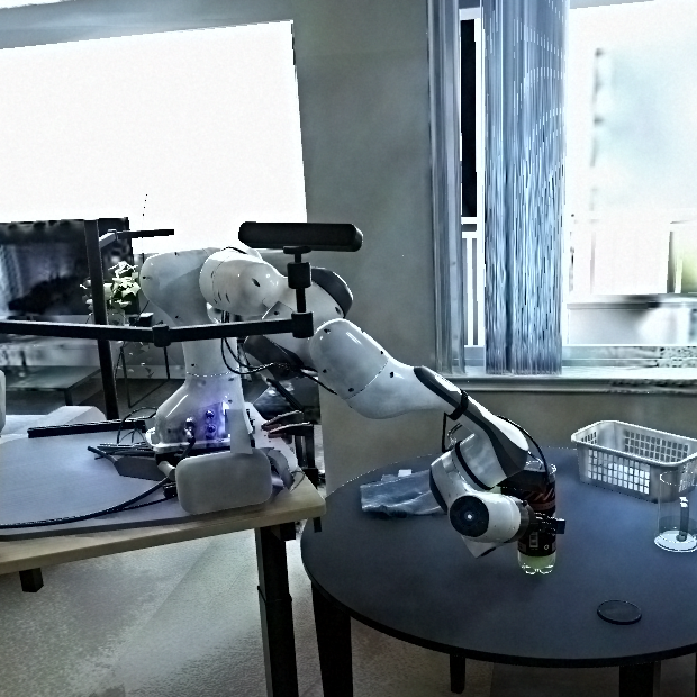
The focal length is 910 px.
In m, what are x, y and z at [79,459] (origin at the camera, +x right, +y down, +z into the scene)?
(-0.574, 0.236, 1.911)

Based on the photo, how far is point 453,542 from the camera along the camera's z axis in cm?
202.1

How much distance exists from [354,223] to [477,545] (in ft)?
4.536

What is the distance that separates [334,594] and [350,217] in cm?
133.1

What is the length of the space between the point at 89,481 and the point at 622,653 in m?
1.047

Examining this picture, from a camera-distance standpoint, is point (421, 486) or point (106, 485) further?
point (421, 486)

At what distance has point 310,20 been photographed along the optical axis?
8.835 feet

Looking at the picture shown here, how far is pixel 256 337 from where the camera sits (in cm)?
154.8

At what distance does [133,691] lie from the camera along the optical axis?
9.062ft

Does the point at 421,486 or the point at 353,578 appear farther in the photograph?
the point at 421,486

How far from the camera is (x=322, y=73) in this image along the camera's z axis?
107.19 inches

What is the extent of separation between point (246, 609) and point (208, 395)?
1628mm

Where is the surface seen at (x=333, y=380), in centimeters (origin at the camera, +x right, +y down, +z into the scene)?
(-2.6, 5.4, 151.7)

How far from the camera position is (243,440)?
1.616 metres

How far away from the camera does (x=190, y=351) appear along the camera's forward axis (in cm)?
182.7

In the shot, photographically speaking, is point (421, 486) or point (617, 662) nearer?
point (617, 662)

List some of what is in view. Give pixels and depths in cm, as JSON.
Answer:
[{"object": "clear mug", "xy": [677, 521], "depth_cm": 191.5}, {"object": "white plastic basket", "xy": [605, 470], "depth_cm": 237.3}]

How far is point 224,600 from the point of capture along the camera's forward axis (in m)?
3.291
